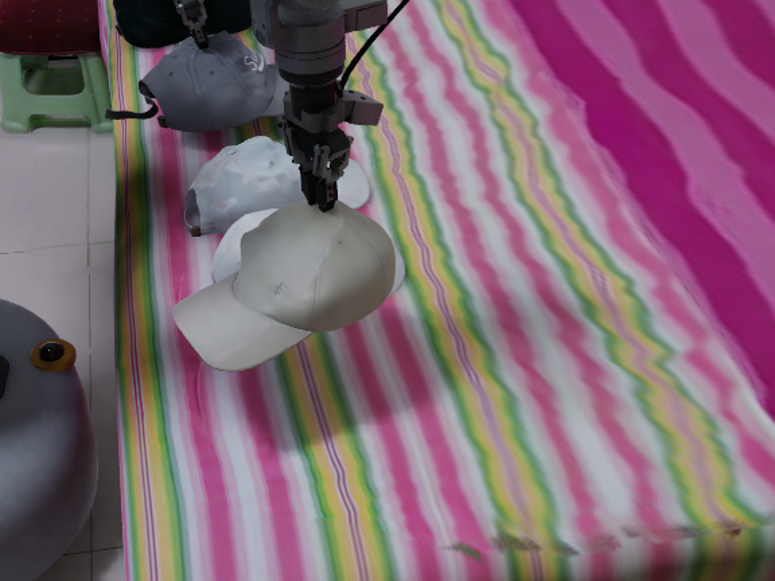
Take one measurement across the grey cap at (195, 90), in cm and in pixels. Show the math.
True size ≈ 15.2 cm
Edges: (186, 39), (202, 131)
Apparent size = √((202 - 186)² + (131 - 39)²) = 93 px
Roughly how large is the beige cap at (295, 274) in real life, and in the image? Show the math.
True size ≈ 25.8 cm
Edges: (181, 332), (384, 231)
Apparent size = √((384 - 181)² + (332 - 231)²) = 227 px
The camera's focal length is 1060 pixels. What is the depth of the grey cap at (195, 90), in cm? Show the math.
Distance = focal length · true size / apparent size = 1060 · 15.2 / 93 = 173.2 cm
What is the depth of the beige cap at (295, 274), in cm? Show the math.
Distance = focal length · true size / apparent size = 1060 · 25.8 / 227 = 120.5 cm
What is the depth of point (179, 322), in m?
1.207
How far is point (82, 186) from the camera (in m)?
2.493
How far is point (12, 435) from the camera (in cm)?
157.6
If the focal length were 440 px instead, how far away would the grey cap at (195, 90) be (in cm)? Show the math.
Distance = focal length · true size / apparent size = 440 · 15.2 / 93 = 71.9 cm
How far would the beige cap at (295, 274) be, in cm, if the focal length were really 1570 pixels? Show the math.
Distance = focal length · true size / apparent size = 1570 · 25.8 / 227 = 178.4 cm
